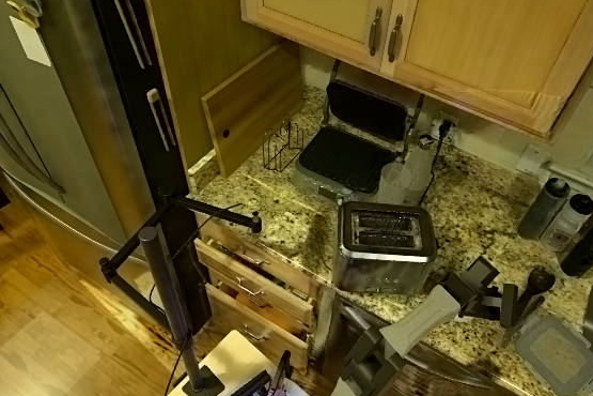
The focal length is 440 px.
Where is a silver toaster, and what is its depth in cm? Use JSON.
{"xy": [373, 253], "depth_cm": 111.1}
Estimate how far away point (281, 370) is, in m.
1.15
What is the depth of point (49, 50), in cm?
96.3
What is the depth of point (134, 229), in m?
1.41
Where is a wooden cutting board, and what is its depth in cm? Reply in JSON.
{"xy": [261, 105], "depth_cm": 152.7}
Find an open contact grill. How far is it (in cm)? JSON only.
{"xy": [352, 163], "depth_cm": 148.0}
